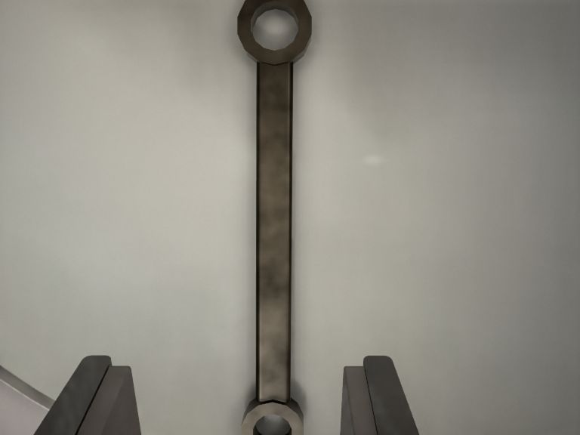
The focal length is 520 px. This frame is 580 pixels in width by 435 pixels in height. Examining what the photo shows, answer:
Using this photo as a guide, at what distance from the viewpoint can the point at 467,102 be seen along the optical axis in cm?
16.0

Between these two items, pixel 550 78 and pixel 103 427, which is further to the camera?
pixel 550 78

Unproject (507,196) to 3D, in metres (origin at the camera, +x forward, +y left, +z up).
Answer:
(0.162, -0.068, 0.006)

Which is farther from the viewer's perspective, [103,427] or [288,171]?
[288,171]

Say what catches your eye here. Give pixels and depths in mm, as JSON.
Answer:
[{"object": "metal wrench", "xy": [273, 364], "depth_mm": 162}]

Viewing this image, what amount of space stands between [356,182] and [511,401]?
87 millimetres

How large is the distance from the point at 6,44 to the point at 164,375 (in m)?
0.12

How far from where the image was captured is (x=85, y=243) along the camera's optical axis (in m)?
0.17

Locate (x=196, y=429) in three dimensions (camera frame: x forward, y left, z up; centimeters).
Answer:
(17.1, 3.1, -7.0)

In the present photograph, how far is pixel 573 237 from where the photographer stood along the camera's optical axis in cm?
16.3

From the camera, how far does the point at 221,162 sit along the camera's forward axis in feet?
0.53

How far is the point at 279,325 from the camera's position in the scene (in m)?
0.16

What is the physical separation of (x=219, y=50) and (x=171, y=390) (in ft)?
0.36

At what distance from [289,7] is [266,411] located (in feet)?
0.40

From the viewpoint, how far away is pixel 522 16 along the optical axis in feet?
0.52

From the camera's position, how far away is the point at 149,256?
0.17 metres

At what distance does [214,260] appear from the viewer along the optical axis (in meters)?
0.17
